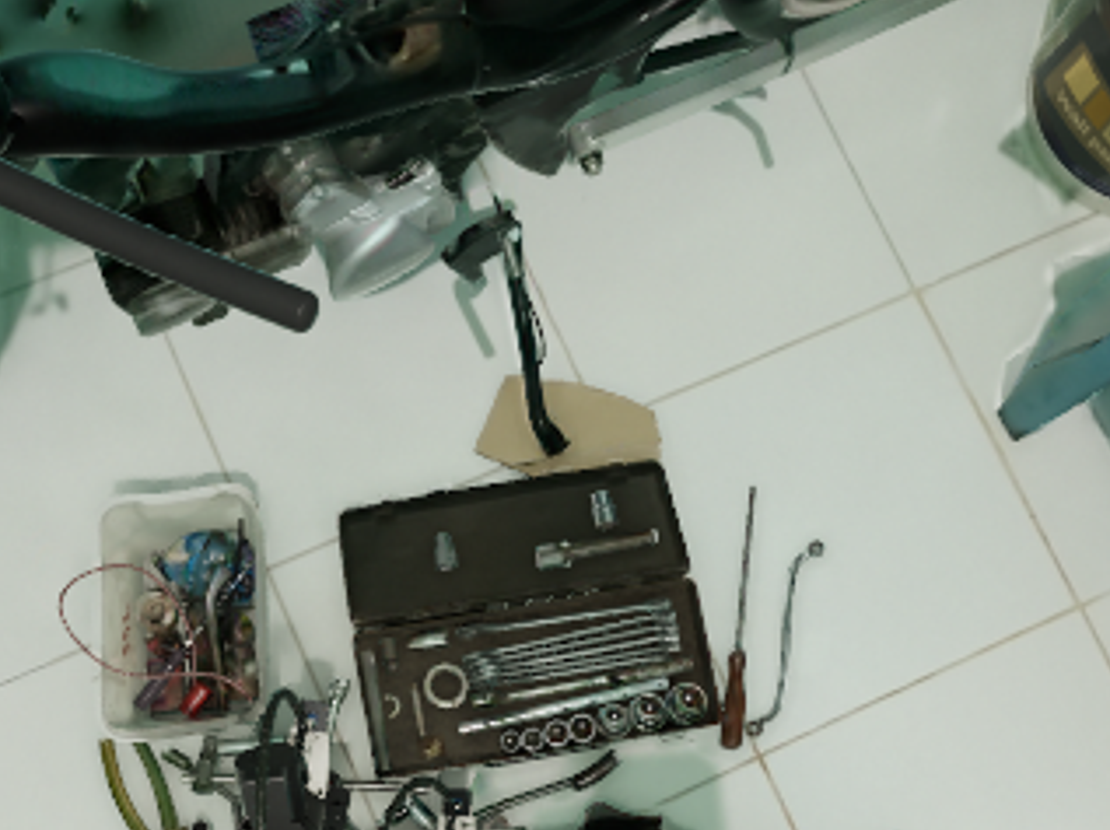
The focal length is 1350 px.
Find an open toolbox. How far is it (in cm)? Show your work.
Pixel: (397, 558)
Opposite edges: (350, 644), (696, 591)
Span in pixels = sqrt((696 - 350)^2 + (644 - 591)^2) = 350 px
Physical span: about 40.8 cm
Depth = focal length * physical span / span in pixels = 1350 * 40.8 / 350 = 157.4 cm
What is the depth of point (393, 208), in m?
1.323
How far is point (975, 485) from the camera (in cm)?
163.2
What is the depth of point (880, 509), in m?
1.619
